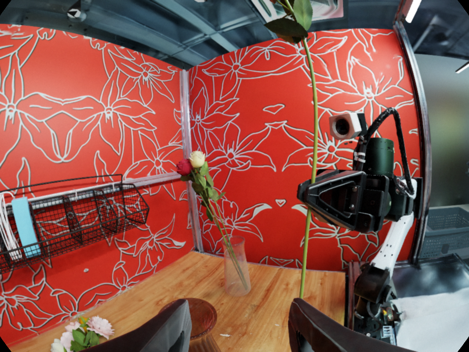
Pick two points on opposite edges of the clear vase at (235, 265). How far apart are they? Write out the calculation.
Physical size: about 7.3 cm
Edge pixels: (223, 267), (247, 265)
Apparent size = sqrt((247 - 223)^2 + (267 - 265)^2) = 24 px
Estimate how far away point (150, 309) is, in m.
0.480
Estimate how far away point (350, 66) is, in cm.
55.0
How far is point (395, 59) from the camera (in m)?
0.458
